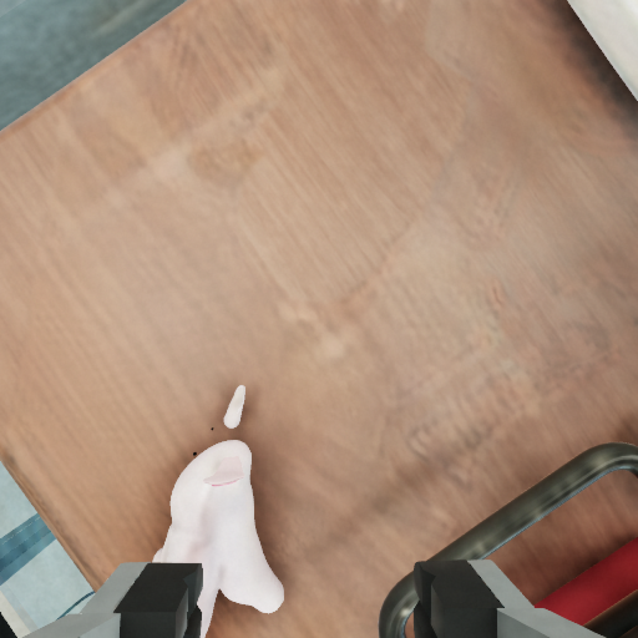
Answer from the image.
<question>How much should the hand move in the plane normal to the approach direction to point right at the spot at pixel x=526, y=385 (cm)? A rough figure will do. Answer in JSON. Use signs: + is right and down.</question>
<answer>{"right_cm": 9, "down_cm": -3}</answer>
<question>how far to strafe and how far to raise or lower to aim at the spot at pixel x=177, y=59
(Unit: cm) A rough figure will do. Answer in JSON. Count right and down as positive.</question>
<answer>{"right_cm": -5, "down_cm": -16}</answer>
<question>Report the depth value at the open drawer at x=504, y=521. (Unit: cm) A rough figure will do. Answer in JSON.</question>
<answer>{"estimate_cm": 12}</answer>
<question>Teleop check — nudging the hand 14 centimeters forward, would it still be short of the pink plush toy at x=213, y=542? Answer in JSON.</question>
<answer>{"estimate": false}</answer>
<question>How far are the gripper fingertips from the spot at pixel x=152, y=329 (cm)? A rough figure will do. Answer in JSON.</question>
<answer>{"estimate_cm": 11}</answer>
